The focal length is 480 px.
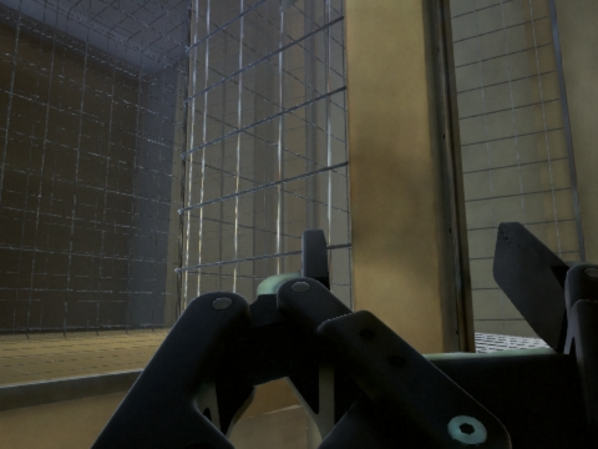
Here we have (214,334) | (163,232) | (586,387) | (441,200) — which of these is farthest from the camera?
(163,232)

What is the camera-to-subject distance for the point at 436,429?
6.8 cm

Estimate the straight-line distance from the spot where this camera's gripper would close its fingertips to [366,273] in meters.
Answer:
0.017

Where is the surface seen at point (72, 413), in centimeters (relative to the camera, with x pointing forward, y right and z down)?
(28.3, -12.8, 10.8)

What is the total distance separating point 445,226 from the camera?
0.162 m

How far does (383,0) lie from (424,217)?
0.087m

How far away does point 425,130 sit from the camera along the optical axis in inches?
6.41

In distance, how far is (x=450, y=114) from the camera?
0.165 meters

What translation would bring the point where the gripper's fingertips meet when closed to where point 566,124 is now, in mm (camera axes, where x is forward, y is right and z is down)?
(348, 259, -119)

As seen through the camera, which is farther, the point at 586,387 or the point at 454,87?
the point at 454,87

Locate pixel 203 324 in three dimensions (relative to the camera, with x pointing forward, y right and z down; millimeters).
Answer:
(104, -20, 21)

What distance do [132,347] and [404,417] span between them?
1.272ft

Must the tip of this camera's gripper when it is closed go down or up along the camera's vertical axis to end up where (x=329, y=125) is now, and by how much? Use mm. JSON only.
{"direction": "up", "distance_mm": 52}

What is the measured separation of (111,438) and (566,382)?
0.253 ft

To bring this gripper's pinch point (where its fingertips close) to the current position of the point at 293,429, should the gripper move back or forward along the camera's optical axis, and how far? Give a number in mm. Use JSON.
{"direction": "forward", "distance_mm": 519}

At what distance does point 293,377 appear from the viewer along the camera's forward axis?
0.392ft

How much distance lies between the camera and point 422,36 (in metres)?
0.169

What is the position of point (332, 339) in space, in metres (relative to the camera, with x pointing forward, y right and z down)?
(0.092, 0.006, 0.022)

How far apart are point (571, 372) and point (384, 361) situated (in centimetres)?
3.6

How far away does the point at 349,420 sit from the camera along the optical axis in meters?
0.079

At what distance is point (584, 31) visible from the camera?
570 millimetres

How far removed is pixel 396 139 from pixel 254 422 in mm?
550

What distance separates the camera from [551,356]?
0.297 ft

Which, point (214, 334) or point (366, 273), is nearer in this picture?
point (214, 334)

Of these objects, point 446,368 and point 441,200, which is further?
point 441,200

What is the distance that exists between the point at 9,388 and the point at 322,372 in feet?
0.742

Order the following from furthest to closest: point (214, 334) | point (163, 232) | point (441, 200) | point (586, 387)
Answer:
point (163, 232)
point (441, 200)
point (214, 334)
point (586, 387)
